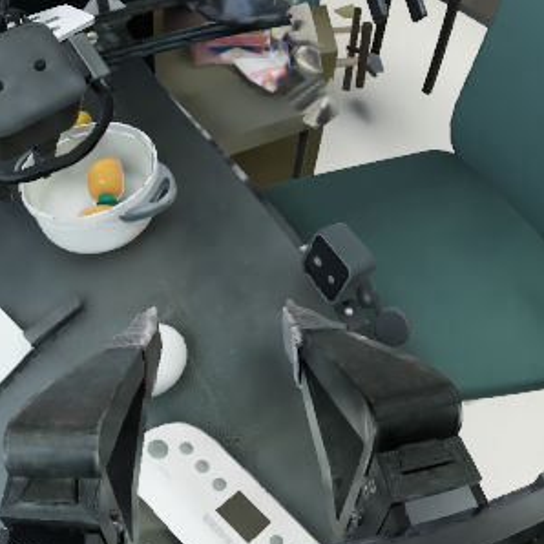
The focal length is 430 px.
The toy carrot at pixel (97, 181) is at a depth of 330 millimetres.
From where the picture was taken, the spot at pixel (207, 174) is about 394 millimetres away.
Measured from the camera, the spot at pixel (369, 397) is 80 millimetres away.
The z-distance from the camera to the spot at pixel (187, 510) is 205 millimetres.
